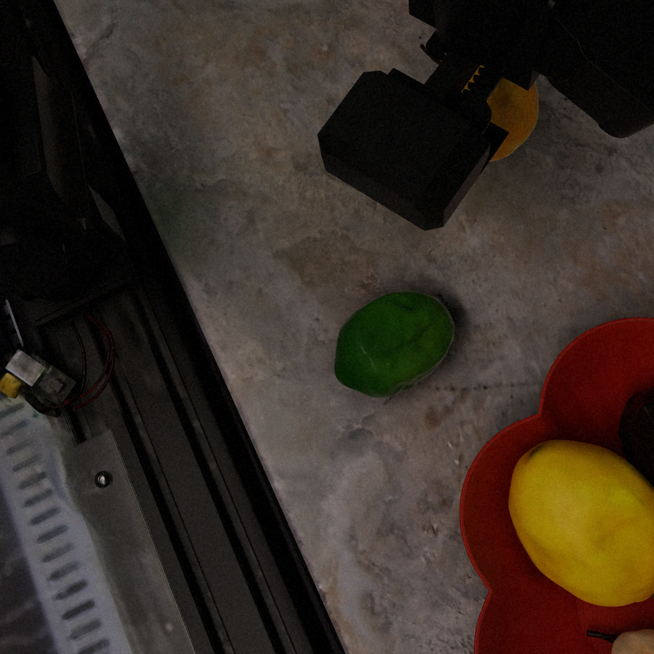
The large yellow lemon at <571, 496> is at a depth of 15 inches.
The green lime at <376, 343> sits 16 inches from the camera.
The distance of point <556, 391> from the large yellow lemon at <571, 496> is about 2 inches.
